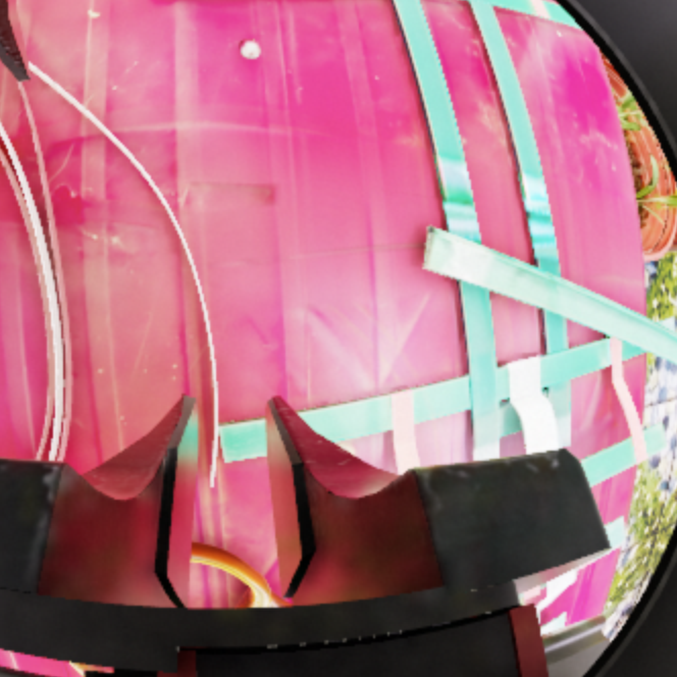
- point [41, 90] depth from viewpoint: 14 centimeters
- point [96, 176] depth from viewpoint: 16 centimeters
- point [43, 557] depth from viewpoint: 3 centimeters
